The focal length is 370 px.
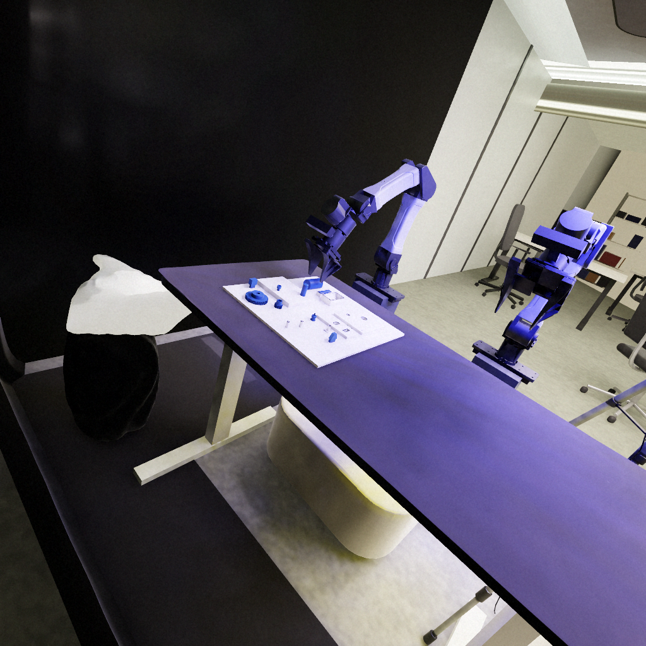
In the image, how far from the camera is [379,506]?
1.155 m

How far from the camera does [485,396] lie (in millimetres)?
946

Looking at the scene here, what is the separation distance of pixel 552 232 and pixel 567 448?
492mm

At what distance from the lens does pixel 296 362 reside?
82.7 cm

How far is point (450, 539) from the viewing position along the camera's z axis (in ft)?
1.815

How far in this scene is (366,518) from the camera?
118.7 centimetres

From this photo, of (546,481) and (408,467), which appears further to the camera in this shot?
(546,481)

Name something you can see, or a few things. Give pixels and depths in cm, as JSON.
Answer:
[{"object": "white task board", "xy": [293, 313], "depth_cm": 101.3}, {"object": "white bag", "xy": [136, 303], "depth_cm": 118.2}]

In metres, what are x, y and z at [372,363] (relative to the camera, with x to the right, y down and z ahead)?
(0.122, 0.100, 0.920)

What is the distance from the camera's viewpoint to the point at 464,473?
0.682 meters

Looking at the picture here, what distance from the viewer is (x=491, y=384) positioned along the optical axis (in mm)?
1011

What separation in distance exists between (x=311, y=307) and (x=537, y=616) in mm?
792

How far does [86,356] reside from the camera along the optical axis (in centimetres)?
119.0

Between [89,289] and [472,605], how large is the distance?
1.490 m

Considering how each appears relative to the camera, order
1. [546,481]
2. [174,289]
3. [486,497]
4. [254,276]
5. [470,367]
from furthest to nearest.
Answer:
1. [254,276]
2. [470,367]
3. [174,289]
4. [546,481]
5. [486,497]

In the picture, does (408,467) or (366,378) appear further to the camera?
(366,378)

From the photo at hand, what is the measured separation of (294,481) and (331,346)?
29.07 inches

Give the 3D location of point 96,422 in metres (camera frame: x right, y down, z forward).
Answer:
(-0.778, 0.341, 1.282)
